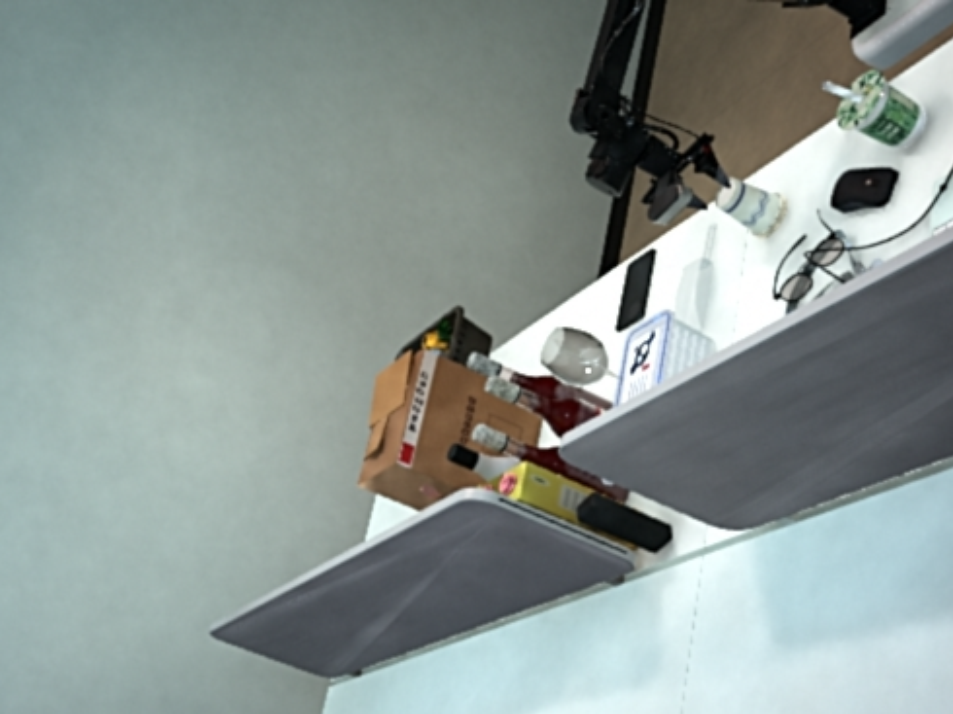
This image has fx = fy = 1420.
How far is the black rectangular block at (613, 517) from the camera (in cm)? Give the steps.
True size ≈ 16.2 cm
Endpoints: (579, 503), (670, 542)
Size in the image = √((670 − 579)² + (542 − 503)²) = 99 px
Depth = focal length × true size ÷ size in the image = 1420 × 16.2 ÷ 99 = 232.4 cm
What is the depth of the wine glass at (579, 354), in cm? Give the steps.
True size ≈ 11.1 cm
Endpoints: (545, 369), (604, 344)
Size in the image = √((604 − 545)² + (369 − 344)²) = 64 px
Depth = focal length × true size ÷ size in the image = 1420 × 11.1 ÷ 64 = 246.3 cm
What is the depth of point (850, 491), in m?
1.877
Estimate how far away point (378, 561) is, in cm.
253.0
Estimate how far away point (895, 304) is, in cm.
148.2
